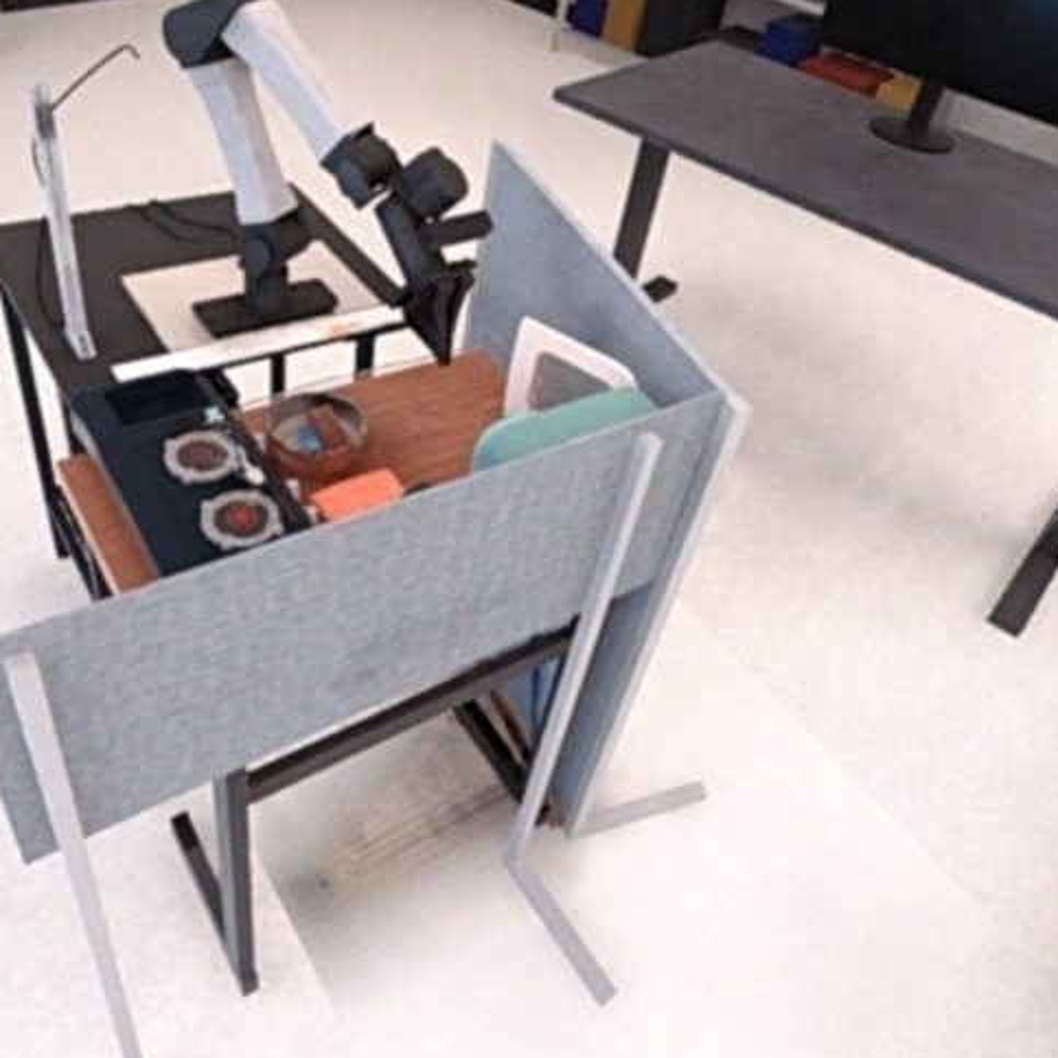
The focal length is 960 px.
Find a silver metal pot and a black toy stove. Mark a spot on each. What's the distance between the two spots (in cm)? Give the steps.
Silver metal pot: at (285, 432), depth ≈ 118.5 cm
Black toy stove: at (191, 445), depth ≈ 108.4 cm
Offset in the image plane ≈ 8.9 cm
Depth offset = 118.5 − 108.4 = 10.1 cm
Distance = √(offset in the image plane² + depth offset²) = √(8.9² + 10.1²) = 13.5 cm
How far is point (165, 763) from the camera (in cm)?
87.8
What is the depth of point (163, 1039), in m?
1.312
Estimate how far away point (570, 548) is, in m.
1.054
